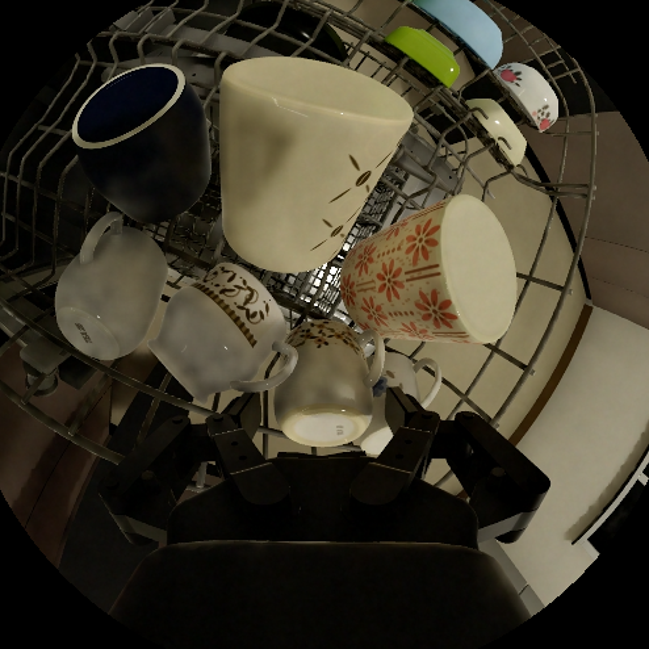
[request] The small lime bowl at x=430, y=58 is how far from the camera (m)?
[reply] 0.100 metres
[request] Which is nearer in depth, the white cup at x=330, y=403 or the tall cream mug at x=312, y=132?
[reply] the tall cream mug
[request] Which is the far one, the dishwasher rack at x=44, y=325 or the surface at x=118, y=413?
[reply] the surface at x=118, y=413
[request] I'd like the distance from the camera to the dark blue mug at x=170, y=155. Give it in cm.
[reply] 7.6 centimetres
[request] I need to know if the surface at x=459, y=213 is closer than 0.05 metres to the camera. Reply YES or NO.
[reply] NO
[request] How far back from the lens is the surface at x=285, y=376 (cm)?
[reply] 13.0 centimetres
